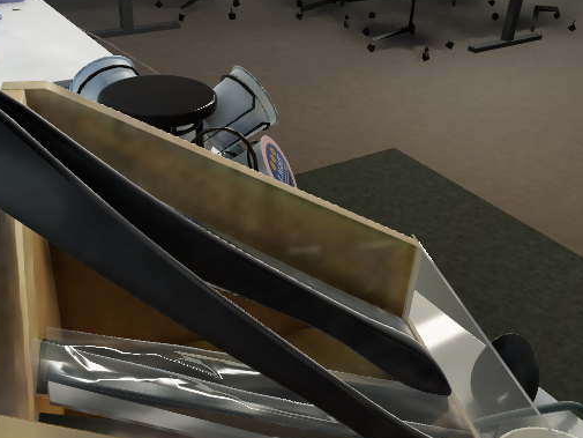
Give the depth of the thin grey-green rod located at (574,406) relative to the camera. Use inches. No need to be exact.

26 in

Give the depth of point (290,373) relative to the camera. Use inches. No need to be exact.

8 in

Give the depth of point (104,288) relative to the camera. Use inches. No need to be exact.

12 in

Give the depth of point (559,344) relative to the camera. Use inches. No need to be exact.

81 in

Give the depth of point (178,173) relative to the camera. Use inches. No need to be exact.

11 in

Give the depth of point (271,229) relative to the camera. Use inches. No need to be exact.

12 in

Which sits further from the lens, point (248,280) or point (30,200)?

point (248,280)

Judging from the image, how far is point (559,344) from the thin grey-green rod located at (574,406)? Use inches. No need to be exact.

60 in

